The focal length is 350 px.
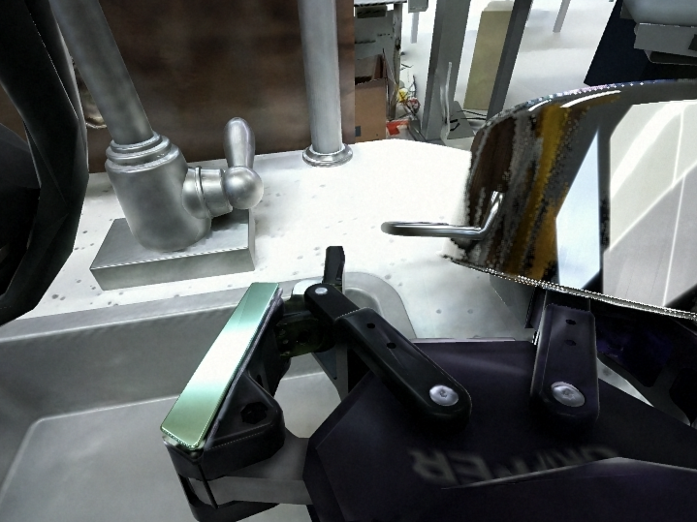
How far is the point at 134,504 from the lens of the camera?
0.18 meters

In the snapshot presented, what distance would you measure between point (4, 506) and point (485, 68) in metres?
2.12

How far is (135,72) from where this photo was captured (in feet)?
0.89

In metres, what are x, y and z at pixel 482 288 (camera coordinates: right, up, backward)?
(0.075, -0.015, -0.200)

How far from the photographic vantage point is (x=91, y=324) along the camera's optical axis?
7.18 inches

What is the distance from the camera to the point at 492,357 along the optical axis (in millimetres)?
92

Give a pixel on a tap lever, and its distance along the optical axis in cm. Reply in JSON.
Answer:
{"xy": [237, 140], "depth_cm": 21.9}

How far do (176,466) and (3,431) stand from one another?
0.693 ft

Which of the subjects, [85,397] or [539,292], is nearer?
[539,292]

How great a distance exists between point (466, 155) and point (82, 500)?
0.36 meters

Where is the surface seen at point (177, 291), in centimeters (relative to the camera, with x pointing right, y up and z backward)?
(-10.0, -1.8, -20.3)

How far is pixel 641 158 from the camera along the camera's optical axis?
0.307 feet

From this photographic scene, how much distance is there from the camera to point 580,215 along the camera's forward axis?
100 mm

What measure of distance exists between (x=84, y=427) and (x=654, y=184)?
29.3 centimetres

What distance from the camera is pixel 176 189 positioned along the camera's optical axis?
18.4 cm

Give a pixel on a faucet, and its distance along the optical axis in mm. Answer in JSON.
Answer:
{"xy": [167, 232], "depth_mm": 191}

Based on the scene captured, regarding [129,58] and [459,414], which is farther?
[129,58]

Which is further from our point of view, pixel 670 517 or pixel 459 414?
pixel 459 414

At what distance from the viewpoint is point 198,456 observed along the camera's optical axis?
6.6 cm
